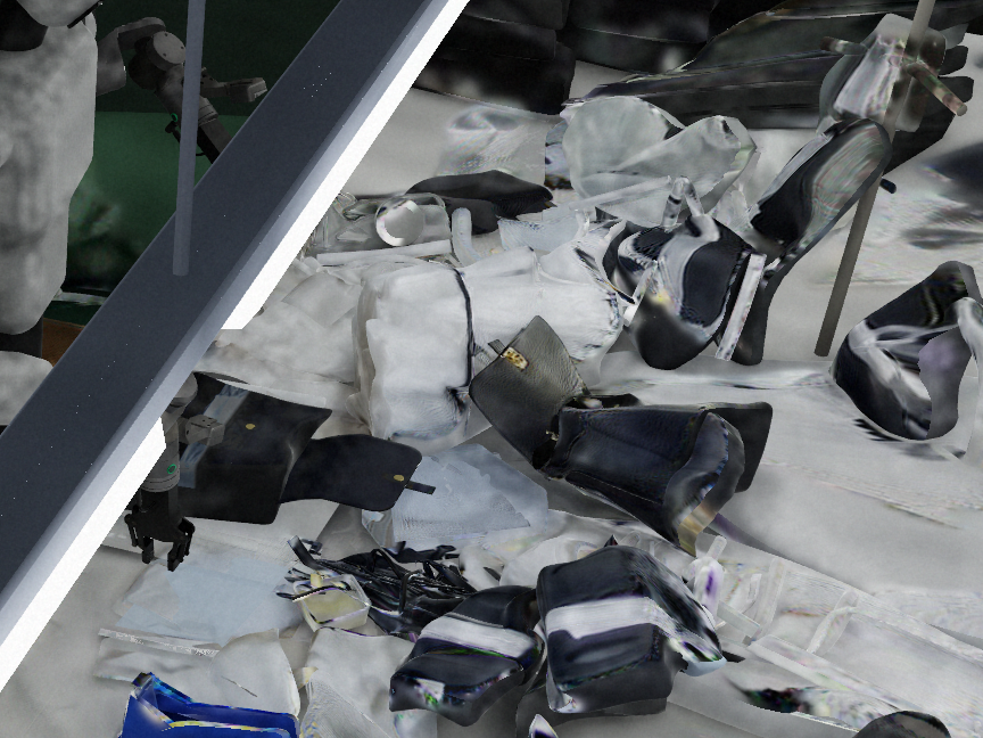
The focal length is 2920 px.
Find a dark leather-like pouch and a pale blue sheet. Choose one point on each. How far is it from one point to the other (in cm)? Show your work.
Dark leather-like pouch: at (674, 448), depth: about 385.2 cm
Pale blue sheet: at (221, 606), depth: about 374.1 cm
Gap in the image plane: about 62.4 cm
Depth gap = 385.2 - 374.1 = 11.1 cm
Distance = sqrt(gap in the image plane^2 + depth gap^2) = sqrt(62.4^2 + 11.1^2) = 63.4 cm
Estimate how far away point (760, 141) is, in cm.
482.9
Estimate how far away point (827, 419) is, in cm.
421.6
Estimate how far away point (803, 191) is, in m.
4.250
